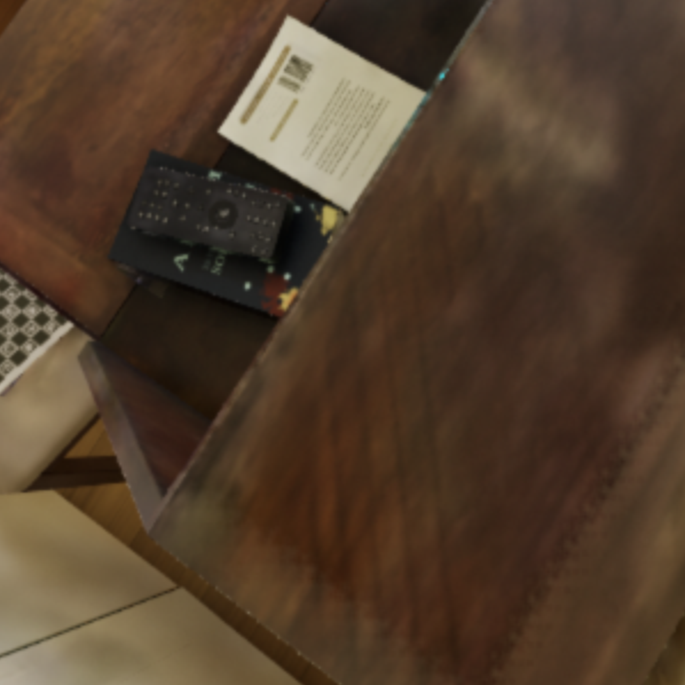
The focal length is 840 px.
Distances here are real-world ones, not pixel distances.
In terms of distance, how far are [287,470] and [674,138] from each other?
0.290 m

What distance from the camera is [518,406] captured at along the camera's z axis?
0.461 meters

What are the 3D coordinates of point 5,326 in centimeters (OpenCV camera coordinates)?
(-44.2, -2.7, 118.7)

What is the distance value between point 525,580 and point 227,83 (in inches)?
22.41

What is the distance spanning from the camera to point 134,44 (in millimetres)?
873

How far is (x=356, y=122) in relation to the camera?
0.751 meters

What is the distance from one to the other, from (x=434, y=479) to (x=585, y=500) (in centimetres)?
8.2

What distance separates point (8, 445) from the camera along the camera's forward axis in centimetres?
122.0

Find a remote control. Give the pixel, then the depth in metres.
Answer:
(163, 207), 0.755 metres

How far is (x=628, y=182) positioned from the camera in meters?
0.458

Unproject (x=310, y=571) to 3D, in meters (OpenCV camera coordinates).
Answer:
(-0.015, 0.124, 0.482)

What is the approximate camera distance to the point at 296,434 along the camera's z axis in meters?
0.492

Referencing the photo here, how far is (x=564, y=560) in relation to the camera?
44.7 cm

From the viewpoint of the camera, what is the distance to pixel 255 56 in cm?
81.6
